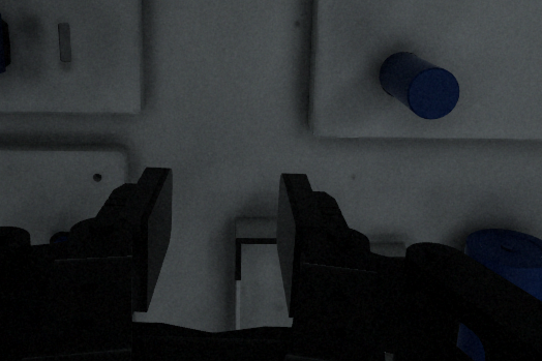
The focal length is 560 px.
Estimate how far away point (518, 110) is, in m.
0.209
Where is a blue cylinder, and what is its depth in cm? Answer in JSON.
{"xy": [427, 85], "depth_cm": 16.9}
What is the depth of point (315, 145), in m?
0.225
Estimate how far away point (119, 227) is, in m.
0.113
